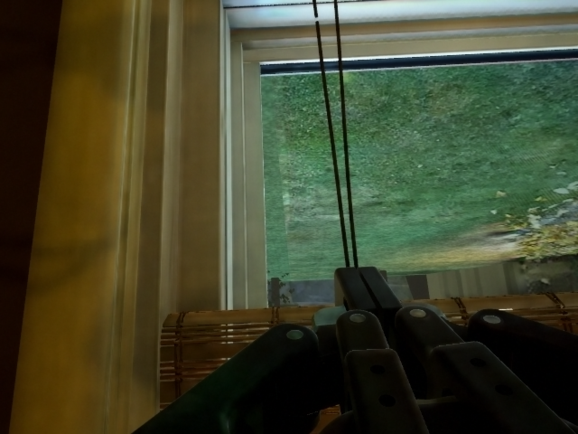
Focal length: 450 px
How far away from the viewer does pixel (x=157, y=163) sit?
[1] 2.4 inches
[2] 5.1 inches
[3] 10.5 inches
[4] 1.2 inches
3
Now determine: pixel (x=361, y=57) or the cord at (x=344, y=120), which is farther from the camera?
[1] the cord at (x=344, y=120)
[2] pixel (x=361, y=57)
2
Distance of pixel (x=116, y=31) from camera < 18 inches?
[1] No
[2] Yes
2
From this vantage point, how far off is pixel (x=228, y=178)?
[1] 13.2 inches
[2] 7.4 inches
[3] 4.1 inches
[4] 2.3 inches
1
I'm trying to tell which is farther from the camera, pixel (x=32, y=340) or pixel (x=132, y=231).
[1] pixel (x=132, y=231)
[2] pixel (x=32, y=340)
1
